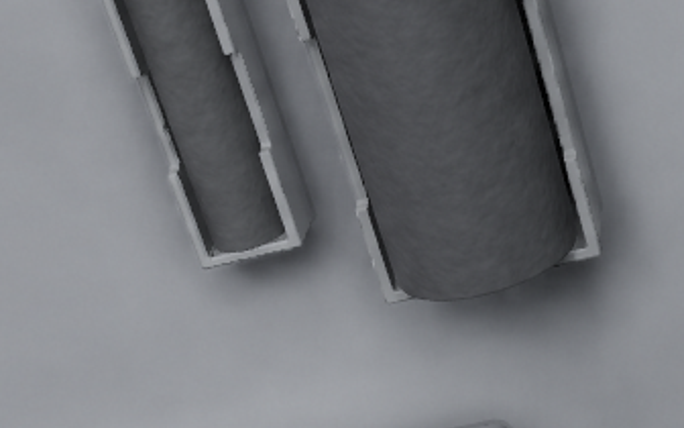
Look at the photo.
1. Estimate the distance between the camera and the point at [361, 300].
Approximately 29.6 cm.
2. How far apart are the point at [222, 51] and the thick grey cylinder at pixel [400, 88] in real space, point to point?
Estimated: 4.0 cm.
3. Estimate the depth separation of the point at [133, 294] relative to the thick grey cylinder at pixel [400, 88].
About 5.6 cm further away.
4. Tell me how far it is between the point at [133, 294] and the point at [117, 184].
Just about 2.2 cm.
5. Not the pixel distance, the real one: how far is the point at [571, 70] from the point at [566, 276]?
Close to 4.0 cm.
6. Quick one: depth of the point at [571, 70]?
About 27.4 cm.
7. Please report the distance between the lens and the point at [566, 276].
I'd estimate 28.9 cm.
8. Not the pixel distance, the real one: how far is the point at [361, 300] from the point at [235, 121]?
~4.5 cm
